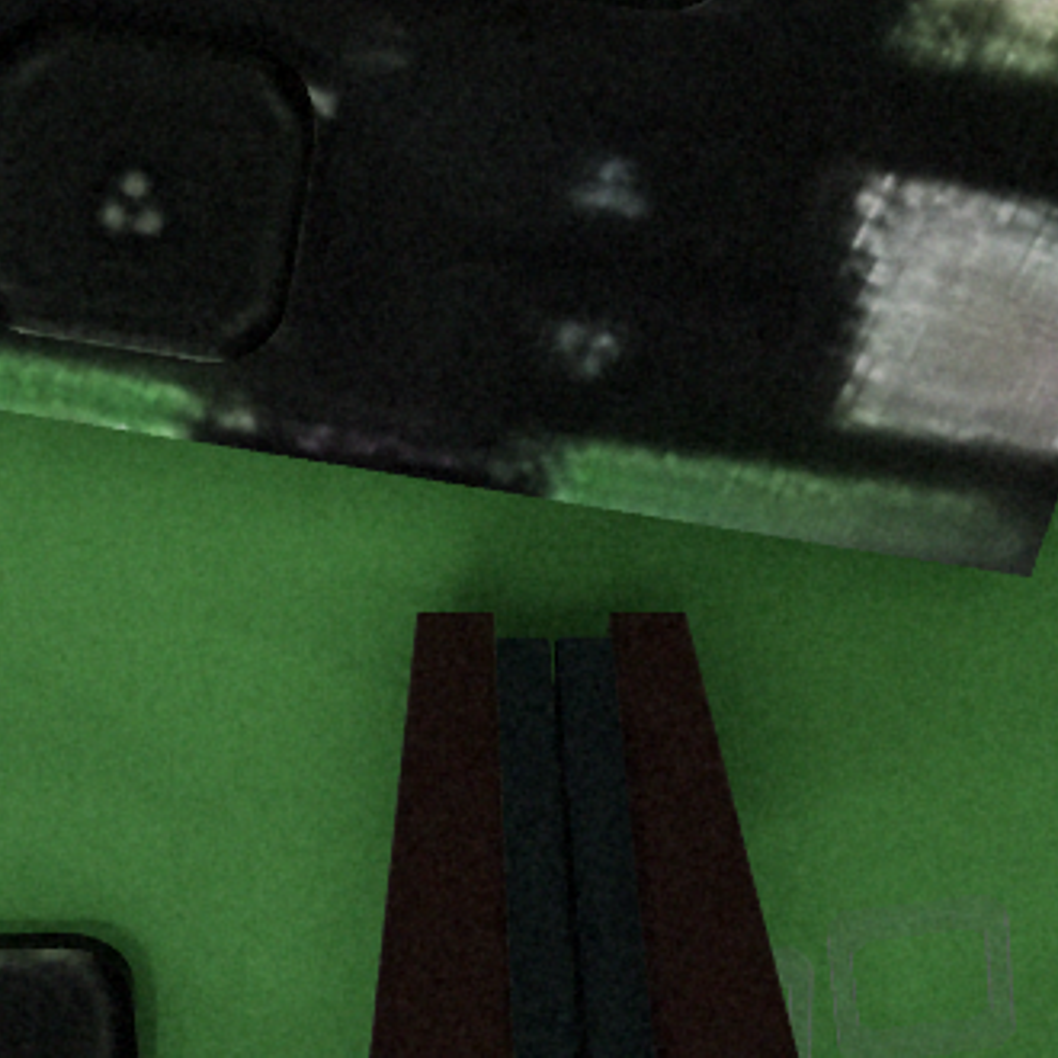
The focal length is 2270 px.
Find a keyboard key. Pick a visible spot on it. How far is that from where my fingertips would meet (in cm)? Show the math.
Where the fingertips would meet: pixel (547, 776), depth ~ 13.1 cm
Keyboard key: pixel (62, 209), depth ~ 11.5 cm
Ahead = object depth - fingertip depth = 11.5 - 13.1 = -1.6 cm
Right of the fingertips ~ -2.6 cm
Down from the fingertips ~ -3.1 cm
Straight-line distance = sqrt(ahead**2 + right**2 + down**2) = sqrt((-1.6)**2 + (-2.6)**2 + (-3.1)**2) = 4.4 cm
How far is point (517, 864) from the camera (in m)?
0.112
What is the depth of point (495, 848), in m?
0.112
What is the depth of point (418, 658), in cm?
12.3
